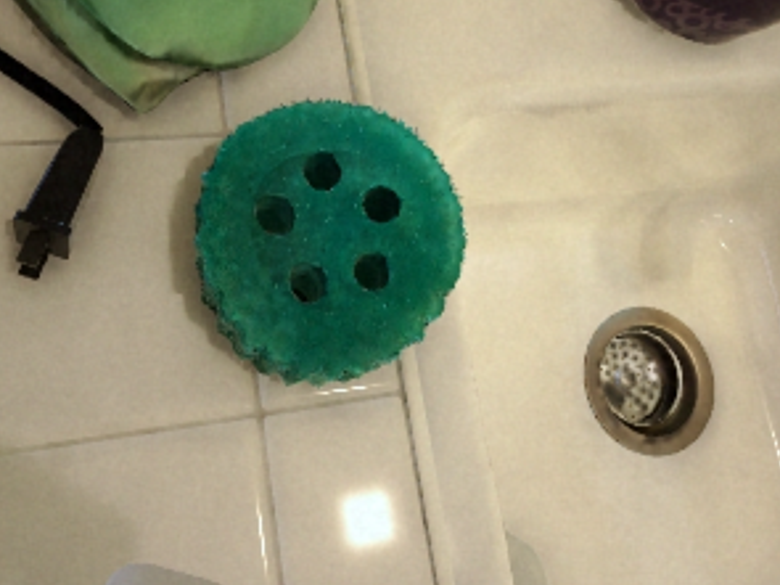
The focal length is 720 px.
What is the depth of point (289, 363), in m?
0.237
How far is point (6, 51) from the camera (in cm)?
27.3
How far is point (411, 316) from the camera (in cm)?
24.5
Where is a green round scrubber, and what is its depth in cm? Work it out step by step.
Position in the image: (376, 213)
Endpoints: (306, 98), (353, 378)
Apparent size = √((353 − 306)² + (378 − 98)²) = 284 px
Real size ≈ 10.0 cm
Distance = focal length × real size / apparent size = 720 × 10.0 / 284 = 25.4 cm
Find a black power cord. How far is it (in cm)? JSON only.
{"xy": [67, 202], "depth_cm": 24.3}
